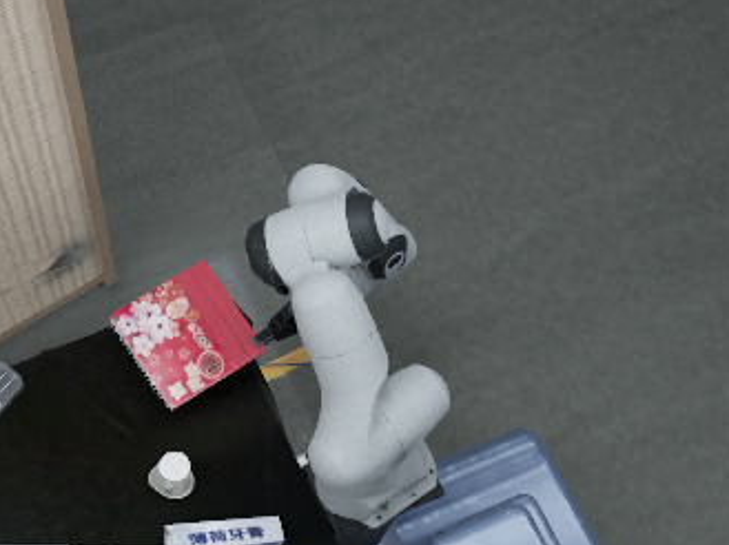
the red desk calendar est. width: 0.21 m.
the red desk calendar observed depth: 2.32 m.
